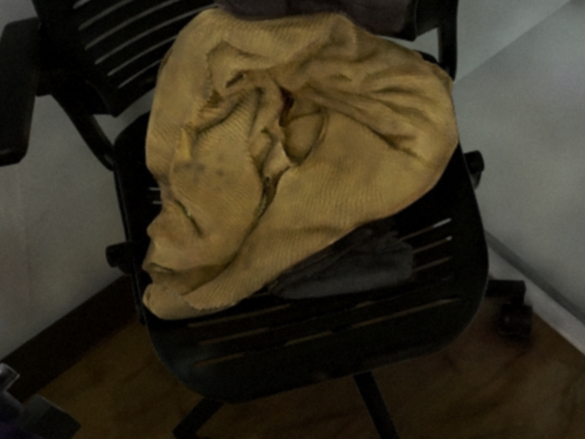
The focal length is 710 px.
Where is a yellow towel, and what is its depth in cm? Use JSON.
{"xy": [325, 148], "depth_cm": 88.5}
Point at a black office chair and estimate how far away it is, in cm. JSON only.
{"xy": [30, 50], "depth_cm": 80.5}
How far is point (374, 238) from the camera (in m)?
0.846
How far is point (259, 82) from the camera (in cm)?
88.1
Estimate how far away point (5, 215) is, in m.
1.085
